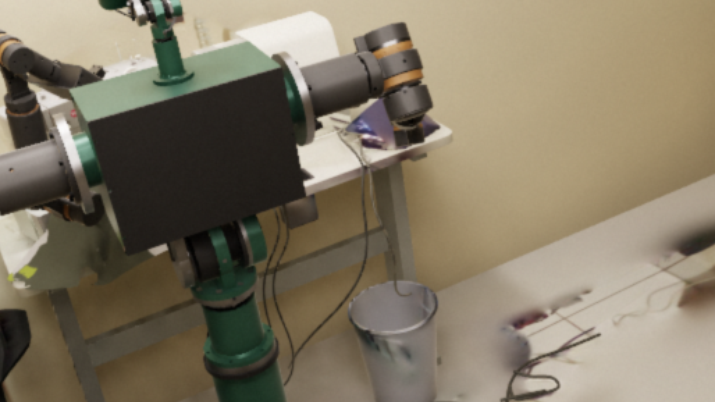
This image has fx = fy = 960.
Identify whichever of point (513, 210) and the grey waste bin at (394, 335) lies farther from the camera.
point (513, 210)
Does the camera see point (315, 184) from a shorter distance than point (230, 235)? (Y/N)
N
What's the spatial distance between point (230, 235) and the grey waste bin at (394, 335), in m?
0.86
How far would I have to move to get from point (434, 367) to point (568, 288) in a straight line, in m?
0.64
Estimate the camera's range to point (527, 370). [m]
2.68
